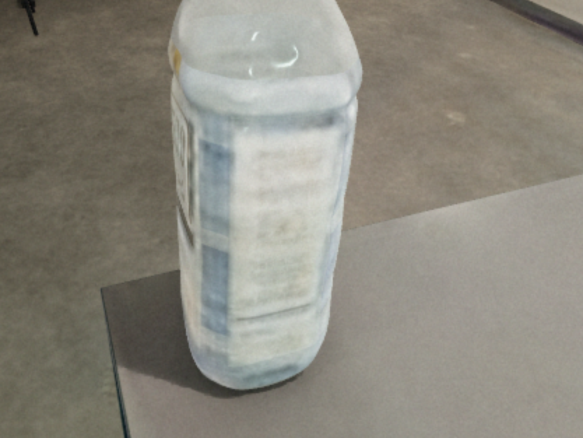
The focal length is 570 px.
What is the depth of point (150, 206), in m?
1.711
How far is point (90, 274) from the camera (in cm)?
146.4
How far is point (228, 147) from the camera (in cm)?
17.4
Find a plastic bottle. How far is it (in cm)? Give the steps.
Pixel: (259, 309)
Endpoints: (175, 162), (352, 153)
Size in pixels = sqrt((352 - 175)^2 + (162 - 153)^2) = 177 px
Physical size: about 6.1 cm
Depth = focal length * physical size / size in pixels = 570 * 6.1 / 177 = 19.6 cm
